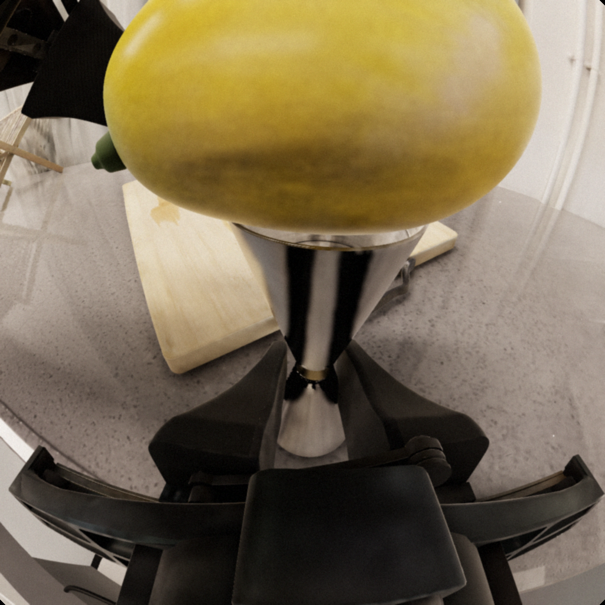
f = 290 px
Question: Is point (120, 334) more remote from the camera than point (323, 324)? Return a boolean.
Answer: True

Question: Is point (435, 249) more remote from the camera than point (414, 385)? Return a boolean.
Answer: True

Question: Is point (137, 143) more remote from the camera than point (562, 422)? Return a boolean.
Answer: False

Question: depth of point (9, 375)
Answer: Point (9, 375) sits about 137 mm away.

